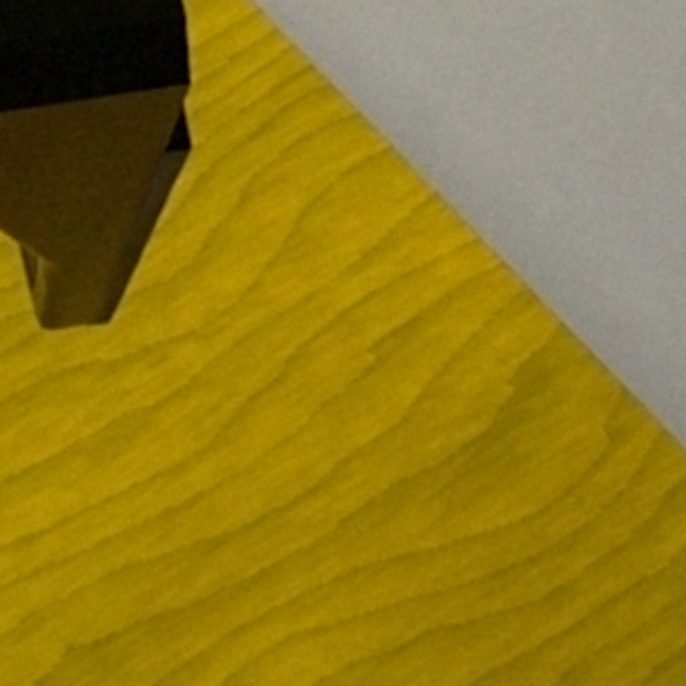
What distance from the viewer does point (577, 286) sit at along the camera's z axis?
505 mm

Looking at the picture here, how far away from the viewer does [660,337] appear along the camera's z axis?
19.51 inches

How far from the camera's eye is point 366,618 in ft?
1.199

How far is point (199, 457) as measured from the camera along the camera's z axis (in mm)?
384

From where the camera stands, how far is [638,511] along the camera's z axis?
0.367 metres

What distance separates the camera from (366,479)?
37.7 centimetres

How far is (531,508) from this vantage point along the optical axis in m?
0.370

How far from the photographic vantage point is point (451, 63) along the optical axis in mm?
539
